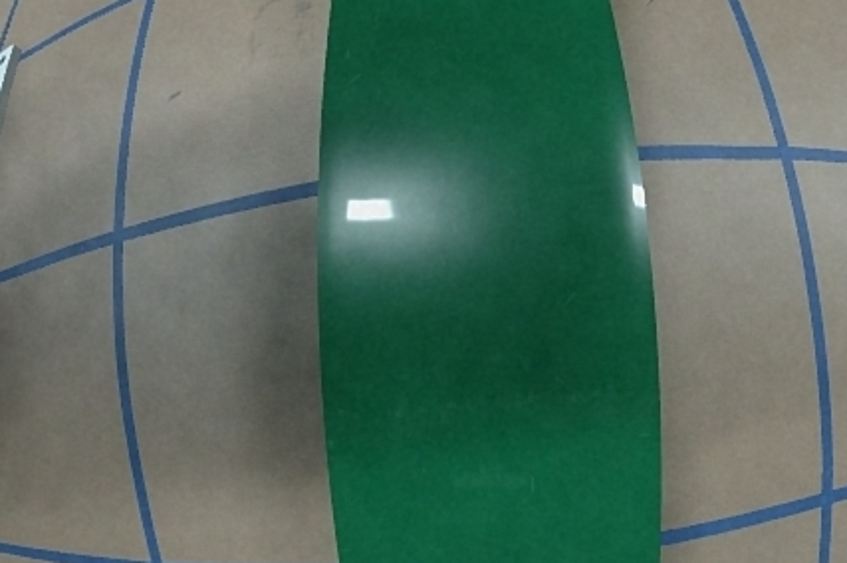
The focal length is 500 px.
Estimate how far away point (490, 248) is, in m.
0.221
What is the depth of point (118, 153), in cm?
29.0
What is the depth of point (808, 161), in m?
0.293
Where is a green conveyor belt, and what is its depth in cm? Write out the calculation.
Location: (500, 90)
Edges: (319, 316), (654, 303)
Size in pixels = √((654 − 319)² + (316 − 303)²) = 335 px
Actual size ≈ 15.0 cm
Depth = focal length × actual size ÷ size in pixels = 500 × 15.0 ÷ 335 = 22.4 cm
